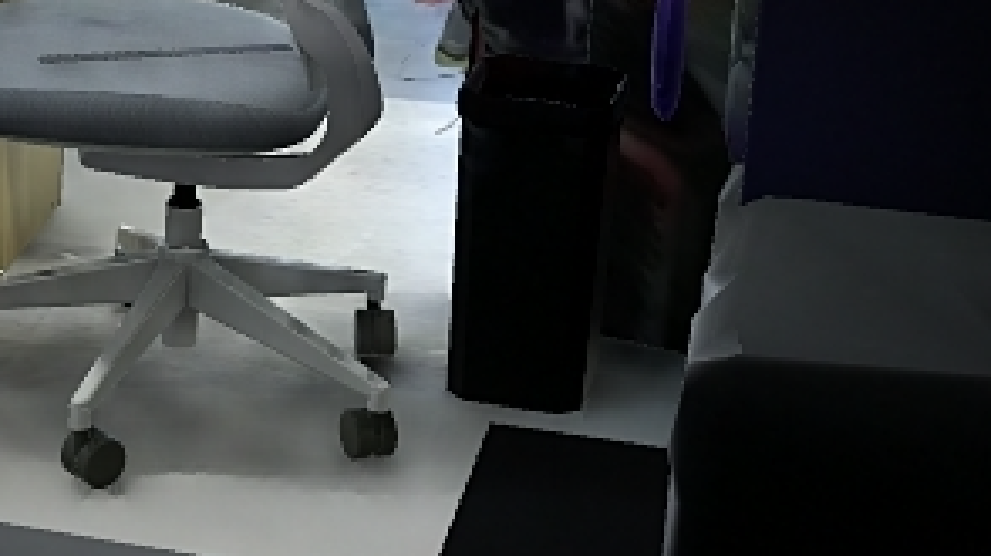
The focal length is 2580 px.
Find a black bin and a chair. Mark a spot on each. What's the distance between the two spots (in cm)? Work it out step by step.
Black bin: at (561, 176), depth ≈ 321.8 cm
Chair: at (146, 109), depth ≈ 297.3 cm
Gap across the image ≈ 52.6 cm
Depth gap = 321.8 − 297.3 = 24.5 cm
Total distance = √(gap across the image² + depth gap²) = √(52.6² + 24.5²) = 58.0 cm
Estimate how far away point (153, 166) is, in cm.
309.1
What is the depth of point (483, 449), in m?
3.177
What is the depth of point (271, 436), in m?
3.199
